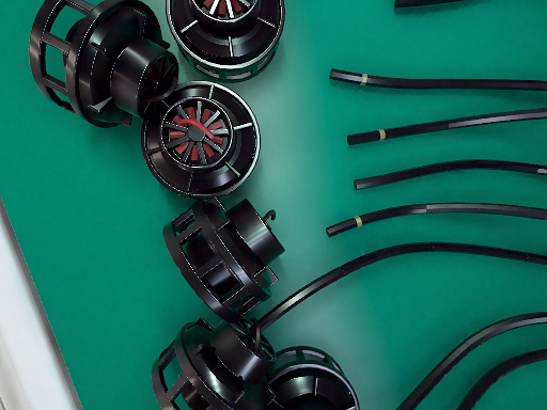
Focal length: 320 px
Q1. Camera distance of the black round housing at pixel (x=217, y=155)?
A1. ~9.9 cm

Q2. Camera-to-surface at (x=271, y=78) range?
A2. ~12.1 cm

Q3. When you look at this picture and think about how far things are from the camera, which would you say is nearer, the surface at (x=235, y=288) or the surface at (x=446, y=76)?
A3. the surface at (x=235, y=288)

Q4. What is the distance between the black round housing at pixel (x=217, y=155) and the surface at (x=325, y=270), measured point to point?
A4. ~6.2 cm

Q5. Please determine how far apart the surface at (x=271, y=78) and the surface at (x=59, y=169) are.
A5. ~8.4 cm

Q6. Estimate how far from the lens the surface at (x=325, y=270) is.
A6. ~12.5 cm

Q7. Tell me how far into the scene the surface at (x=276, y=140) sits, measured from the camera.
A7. ~12.2 cm

